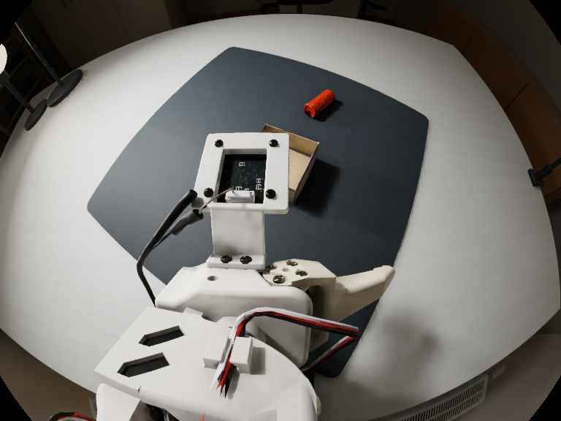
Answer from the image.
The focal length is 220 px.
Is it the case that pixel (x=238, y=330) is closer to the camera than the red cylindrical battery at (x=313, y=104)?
Yes
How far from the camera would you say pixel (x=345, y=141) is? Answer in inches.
Approximately 10.7 in
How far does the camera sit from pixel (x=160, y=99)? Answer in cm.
Approximately 31.3 cm
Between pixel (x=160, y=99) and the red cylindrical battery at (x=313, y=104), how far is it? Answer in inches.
Approximately 10.2 in
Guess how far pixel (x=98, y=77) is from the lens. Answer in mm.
Approximately 371 mm
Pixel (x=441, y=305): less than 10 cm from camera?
No
